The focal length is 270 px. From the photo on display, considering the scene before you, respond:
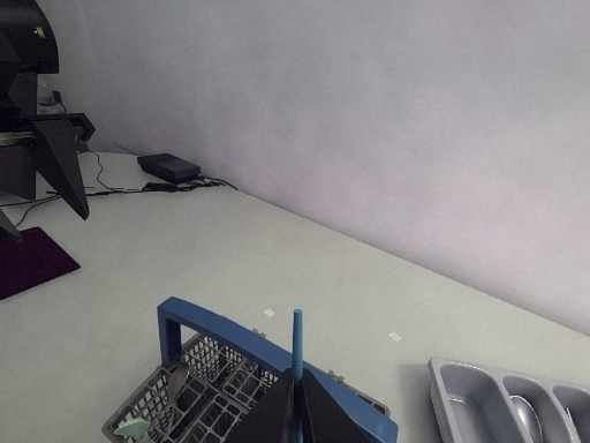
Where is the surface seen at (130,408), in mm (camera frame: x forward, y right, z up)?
(251, -153, -175)

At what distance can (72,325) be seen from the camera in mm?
445

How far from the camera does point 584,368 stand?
1.522 feet

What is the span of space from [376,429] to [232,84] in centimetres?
96.9

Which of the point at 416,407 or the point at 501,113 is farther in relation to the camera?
the point at 501,113

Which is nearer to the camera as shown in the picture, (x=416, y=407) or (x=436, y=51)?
(x=416, y=407)

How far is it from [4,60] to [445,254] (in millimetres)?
761

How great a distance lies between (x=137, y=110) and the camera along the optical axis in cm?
132.7

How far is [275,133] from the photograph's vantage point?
2.788 feet

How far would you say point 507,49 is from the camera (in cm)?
47.4

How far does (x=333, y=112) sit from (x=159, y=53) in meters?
0.834

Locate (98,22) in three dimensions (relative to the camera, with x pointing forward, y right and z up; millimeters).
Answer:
(1282, -937, 948)

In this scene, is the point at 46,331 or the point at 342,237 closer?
the point at 46,331

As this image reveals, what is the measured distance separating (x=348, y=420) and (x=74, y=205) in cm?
28.2

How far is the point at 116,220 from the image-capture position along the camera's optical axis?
74.6cm

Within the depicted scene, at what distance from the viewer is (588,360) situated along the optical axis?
47.9 centimetres

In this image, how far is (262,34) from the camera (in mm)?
763
